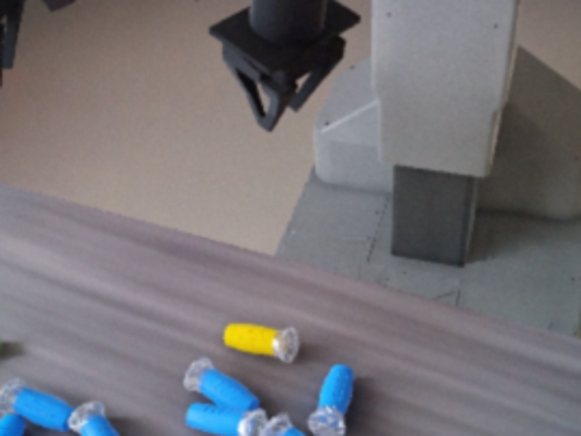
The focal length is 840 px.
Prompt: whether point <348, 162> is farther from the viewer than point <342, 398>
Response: yes

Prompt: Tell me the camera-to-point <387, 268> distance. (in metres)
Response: Estimated at 1.37 m.

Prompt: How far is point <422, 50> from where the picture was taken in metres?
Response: Close to 1.09 m.

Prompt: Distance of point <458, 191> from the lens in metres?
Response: Around 1.26 m.

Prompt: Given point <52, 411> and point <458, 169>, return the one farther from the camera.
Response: Point <458, 169>, by depth.

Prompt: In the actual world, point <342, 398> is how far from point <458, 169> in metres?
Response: Around 0.69 m, point to point.

